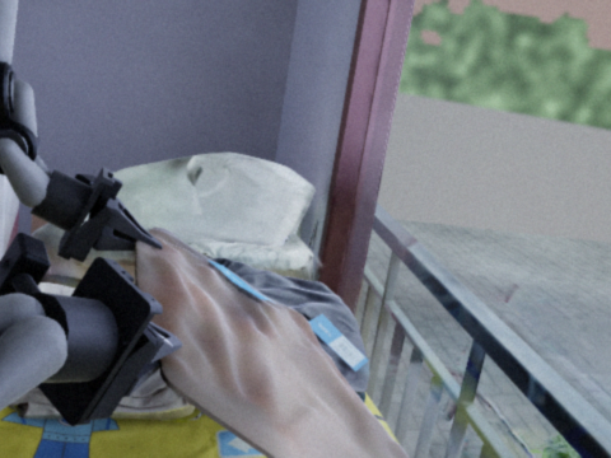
What's the camera's distance to pixel (x=284, y=451), in m? Leave out the unit.

0.52

Distance of pixel (x=105, y=145) relative to pixel (x=284, y=451), in m? Leave out the unit.

1.67

Need to know how much deeper pixel (x=348, y=171) is than pixel (x=22, y=386). Measure in m. Leave out the unit.

1.04

Please tell me the depth of pixel (x=252, y=361) as seen from the camera. Measure in m. Leave out the unit.

0.64

Camera-to-pixel (x=60, y=111) range, in m? Leave out the unit.

1.97

What's the depth to pixel (x=243, y=76), in m? Leave out the unit.

2.04

What is the distance between the camera and pixel (x=105, y=145), in m? Leave out the unit.

2.02

